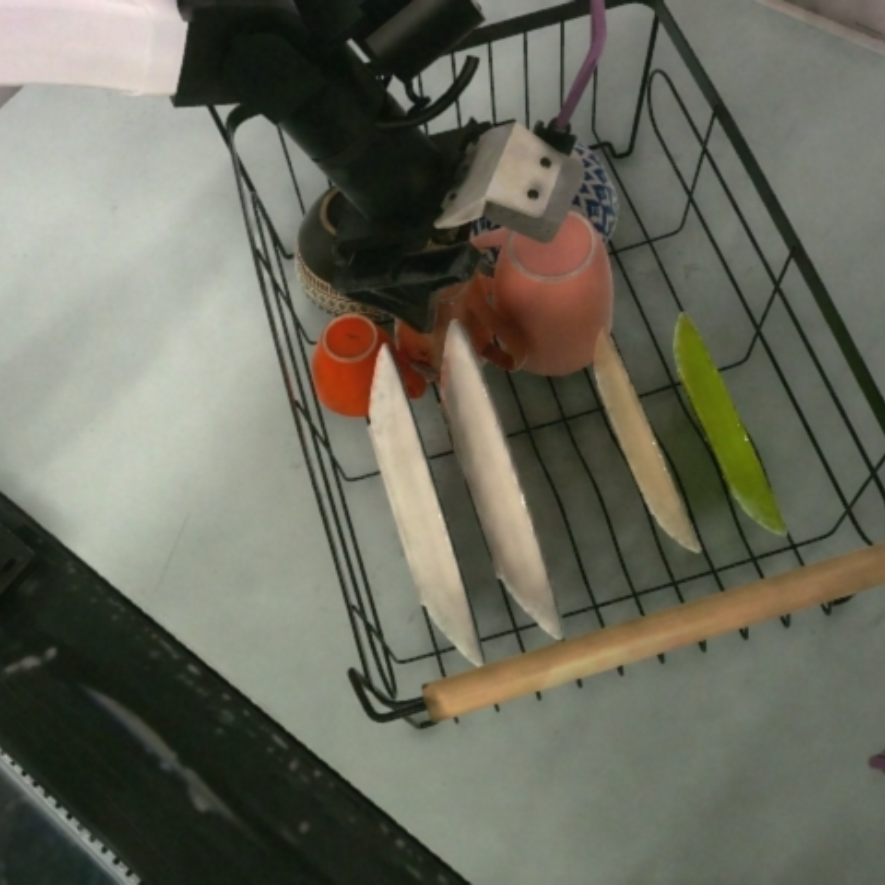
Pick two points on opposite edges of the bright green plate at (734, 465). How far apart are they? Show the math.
Actual size ≈ 13.4 cm
Edge pixels: (676, 326), (769, 530)
Apparent size = sqrt((769 - 676)^2 + (530 - 326)^2) = 224 px
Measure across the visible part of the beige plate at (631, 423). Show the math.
Actual size ≈ 13.2 cm
Edge pixels: (596, 341), (680, 543)
Apparent size = sqrt((680 - 596)^2 + (543 - 341)^2) = 219 px
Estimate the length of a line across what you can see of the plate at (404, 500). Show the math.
Actual size ≈ 16.9 cm
Edge pixels: (375, 367), (460, 652)
Apparent size = sqrt((460 - 375)^2 + (652 - 367)^2) = 297 px
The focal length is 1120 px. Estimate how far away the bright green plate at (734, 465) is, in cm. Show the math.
Distance = focal length * actual size / apparent size = 1120 * 13.4 / 224 = 67.0 cm
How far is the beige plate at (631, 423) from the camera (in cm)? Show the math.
Distance = focal length * actual size / apparent size = 1120 * 13.2 / 219 = 67.5 cm
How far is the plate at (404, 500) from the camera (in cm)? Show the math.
Distance = focal length * actual size / apparent size = 1120 * 16.9 / 297 = 63.7 cm
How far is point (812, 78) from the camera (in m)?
0.89
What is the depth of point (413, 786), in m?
0.70
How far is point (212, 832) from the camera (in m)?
0.70
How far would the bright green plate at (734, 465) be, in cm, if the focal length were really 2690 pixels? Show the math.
Distance = focal length * actual size / apparent size = 2690 * 13.4 / 224 = 160.9 cm
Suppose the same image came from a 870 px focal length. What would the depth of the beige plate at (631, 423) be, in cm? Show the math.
Distance = focal length * actual size / apparent size = 870 * 13.2 / 219 = 52.4 cm
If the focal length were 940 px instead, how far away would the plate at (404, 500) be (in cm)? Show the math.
Distance = focal length * actual size / apparent size = 940 * 16.9 / 297 = 53.5 cm
